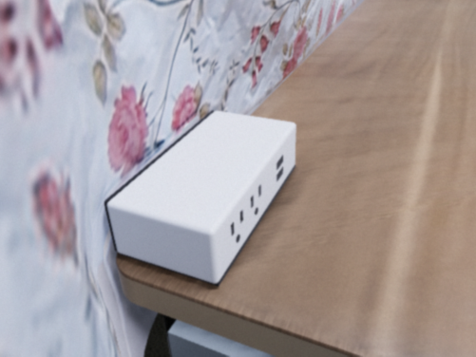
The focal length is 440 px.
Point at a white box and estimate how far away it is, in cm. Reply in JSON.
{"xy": [169, 229], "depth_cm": 24.5}
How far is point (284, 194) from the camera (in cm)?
33.3
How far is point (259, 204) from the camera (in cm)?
29.4
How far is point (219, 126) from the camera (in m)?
0.340
